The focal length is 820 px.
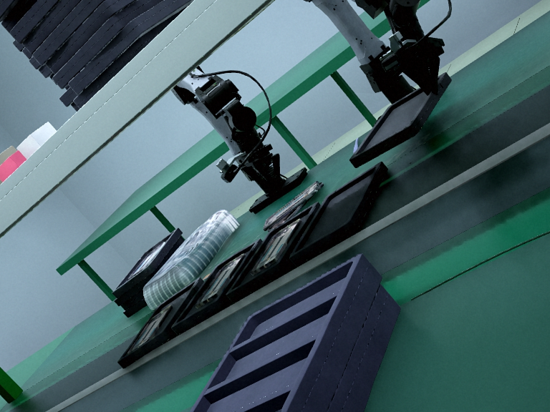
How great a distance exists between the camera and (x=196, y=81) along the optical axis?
1.976 meters

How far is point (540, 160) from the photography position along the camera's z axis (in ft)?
3.759

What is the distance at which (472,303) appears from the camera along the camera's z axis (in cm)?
93.6

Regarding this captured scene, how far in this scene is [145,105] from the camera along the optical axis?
3.460 feet

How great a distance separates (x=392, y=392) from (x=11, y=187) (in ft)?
2.152

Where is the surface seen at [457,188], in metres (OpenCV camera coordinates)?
(0.287, -0.028, 1.289)

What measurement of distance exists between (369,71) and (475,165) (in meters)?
0.684

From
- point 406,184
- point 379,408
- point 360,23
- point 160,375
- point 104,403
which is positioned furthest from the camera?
point 360,23

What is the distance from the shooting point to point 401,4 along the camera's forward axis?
5.172 feet

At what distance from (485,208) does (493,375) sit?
0.400 metres

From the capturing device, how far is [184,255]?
220.5 centimetres

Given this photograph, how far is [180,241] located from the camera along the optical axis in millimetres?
2452

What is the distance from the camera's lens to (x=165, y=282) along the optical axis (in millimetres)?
2112

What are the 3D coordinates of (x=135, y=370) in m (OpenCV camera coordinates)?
(-0.305, 0.360, 1.784)

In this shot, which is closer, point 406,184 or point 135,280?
point 406,184

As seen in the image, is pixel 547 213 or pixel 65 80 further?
pixel 65 80

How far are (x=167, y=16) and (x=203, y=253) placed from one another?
1063 millimetres
